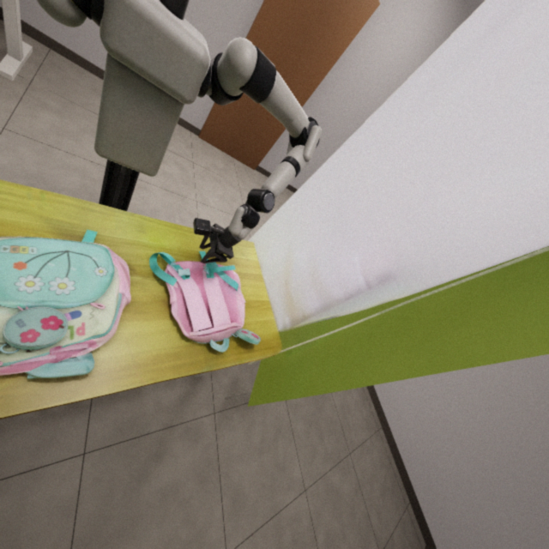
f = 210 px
For this photo, is point (221,196) or point (57,148) closer to the camera? Answer in JSON.
Answer: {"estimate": "point (57,148)"}
Can you tell how far point (40,228) is from the camera (cm)? Answer in JSON.
Answer: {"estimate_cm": 56.6}
How much is the distance from point (57,148) to point (221,196) (cm)? Answer in JSON.
Answer: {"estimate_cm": 129.9}
How far from the camera would you say point (233,526) is (cm)? Answer in JSON.
Answer: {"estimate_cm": 110.7}
